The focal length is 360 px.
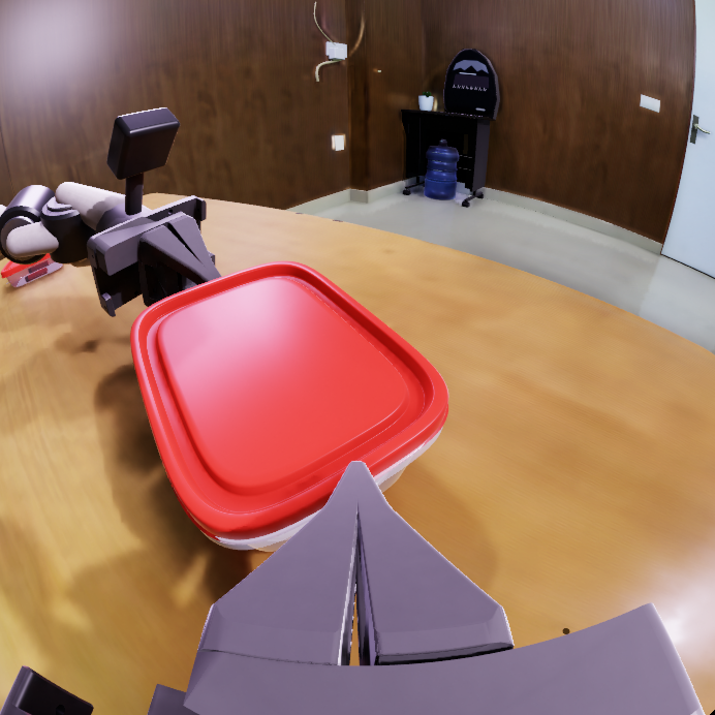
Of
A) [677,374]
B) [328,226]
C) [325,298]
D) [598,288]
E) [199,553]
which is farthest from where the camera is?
[598,288]

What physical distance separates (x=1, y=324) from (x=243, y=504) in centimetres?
47.1

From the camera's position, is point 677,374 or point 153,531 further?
point 677,374

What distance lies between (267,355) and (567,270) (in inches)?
66.96

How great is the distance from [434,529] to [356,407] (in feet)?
0.242

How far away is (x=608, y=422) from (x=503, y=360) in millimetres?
91

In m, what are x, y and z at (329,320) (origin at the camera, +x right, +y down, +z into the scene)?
(-0.014, -0.018, 0.178)

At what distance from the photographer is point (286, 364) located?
154 mm

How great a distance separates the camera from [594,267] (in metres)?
1.503

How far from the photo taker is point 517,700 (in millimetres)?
27

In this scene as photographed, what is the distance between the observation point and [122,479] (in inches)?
6.51

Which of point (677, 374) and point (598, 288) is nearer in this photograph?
point (677, 374)

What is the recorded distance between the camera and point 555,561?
134 mm

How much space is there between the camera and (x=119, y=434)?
190 millimetres

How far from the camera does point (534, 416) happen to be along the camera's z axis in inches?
8.11

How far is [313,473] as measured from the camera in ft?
0.396

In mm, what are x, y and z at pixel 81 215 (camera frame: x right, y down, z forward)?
(-228, -116, 215)
